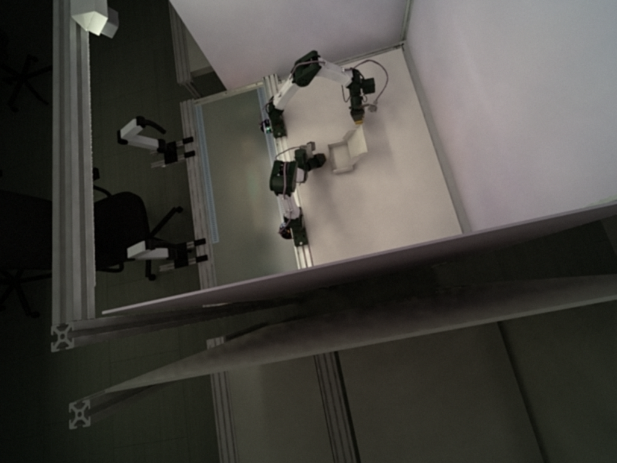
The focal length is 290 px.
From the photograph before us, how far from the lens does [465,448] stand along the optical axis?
1.185m

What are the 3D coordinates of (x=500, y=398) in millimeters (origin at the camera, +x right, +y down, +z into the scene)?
(790, 688, 1199)

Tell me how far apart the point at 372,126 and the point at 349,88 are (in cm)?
24.8

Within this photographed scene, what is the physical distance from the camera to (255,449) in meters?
1.312

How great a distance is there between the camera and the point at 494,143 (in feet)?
3.339

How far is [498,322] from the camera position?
1298 mm

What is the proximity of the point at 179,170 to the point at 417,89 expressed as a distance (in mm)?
1989

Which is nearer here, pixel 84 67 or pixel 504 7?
pixel 84 67

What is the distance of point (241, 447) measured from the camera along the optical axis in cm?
132.3

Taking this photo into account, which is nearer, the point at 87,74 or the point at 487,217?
the point at 87,74

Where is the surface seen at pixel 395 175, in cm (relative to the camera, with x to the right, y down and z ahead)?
(43.5, -27.8, 145.5)

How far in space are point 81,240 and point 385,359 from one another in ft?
3.981

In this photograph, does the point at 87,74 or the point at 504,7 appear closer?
the point at 87,74

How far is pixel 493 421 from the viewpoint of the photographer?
3.897 ft

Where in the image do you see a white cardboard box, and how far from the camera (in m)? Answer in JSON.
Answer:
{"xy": [358, 148], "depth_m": 1.397}

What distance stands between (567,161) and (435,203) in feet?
2.206

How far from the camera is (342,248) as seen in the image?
1.425 meters

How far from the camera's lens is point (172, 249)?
4.797ft
